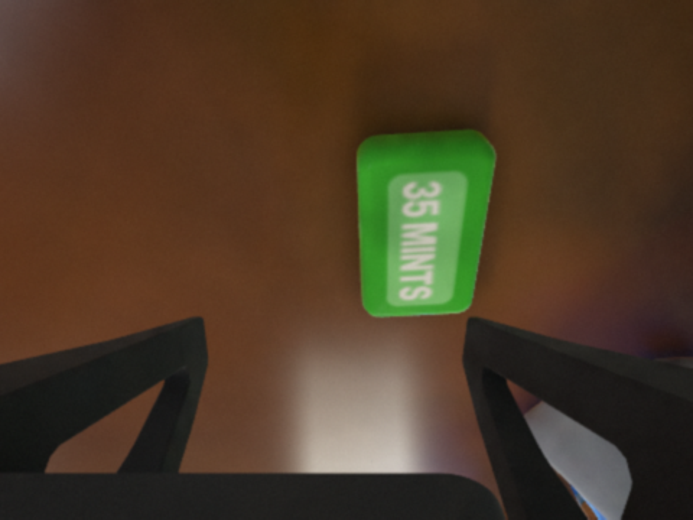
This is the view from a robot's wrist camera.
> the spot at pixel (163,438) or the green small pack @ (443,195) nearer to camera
the spot at pixel (163,438)
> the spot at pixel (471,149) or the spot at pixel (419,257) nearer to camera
the spot at pixel (471,149)
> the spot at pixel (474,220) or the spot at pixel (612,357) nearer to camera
the spot at pixel (612,357)
